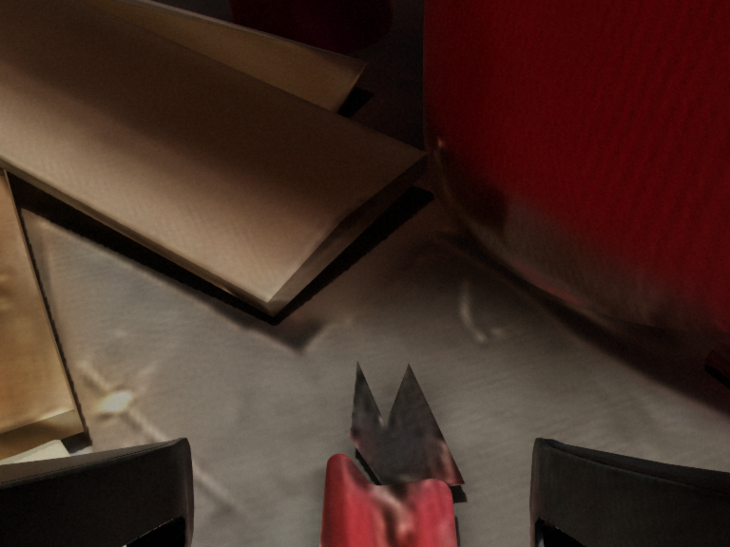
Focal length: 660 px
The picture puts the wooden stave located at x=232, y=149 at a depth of 8.3in.
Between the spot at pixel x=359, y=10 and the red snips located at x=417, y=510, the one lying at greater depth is the spot at pixel x=359, y=10.
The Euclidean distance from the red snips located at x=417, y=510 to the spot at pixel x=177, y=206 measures 4.5in.
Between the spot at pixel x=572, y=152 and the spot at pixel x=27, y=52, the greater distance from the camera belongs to the spot at pixel x=27, y=52.
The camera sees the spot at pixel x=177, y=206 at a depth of 7.8in.
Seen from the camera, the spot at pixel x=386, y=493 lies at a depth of 5.7in.
